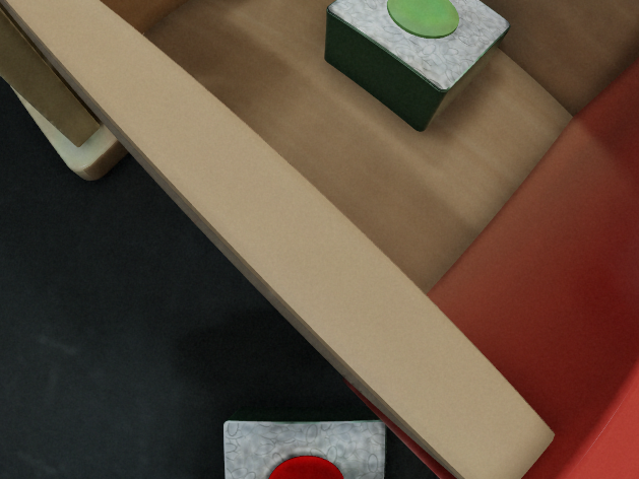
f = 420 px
Prompt: For this image, determine the depth of the spot at (144, 300).
Response: Roughly 114 millimetres.

Prompt: Tell me the distance between the camera and the spot at (122, 261).
Response: Looks like 117 millimetres.

Prompt: what's the real distance the spot at (181, 314) to the spot at (144, 300)
Response: Close to 12 millimetres.

Prompt: depth from camera for the spot at (636, 14)
Response: Roughly 74 millimetres.

Prompt: Given 70 millimetres, is the spot at (156, 308) nearer the camera than that? Answer yes or no.
Response: no

Prompt: Could you check if the spot at (181, 314) is closer to the camera than 68 millimetres? Answer yes or no.
Response: no

Prompt: Work out how far the spot at (127, 328) is from the camera's viewpoint.
Response: About 112 millimetres.

Prompt: Compute the depth of the spot at (143, 367) in camera coordinates.
Response: About 110 millimetres from the camera.

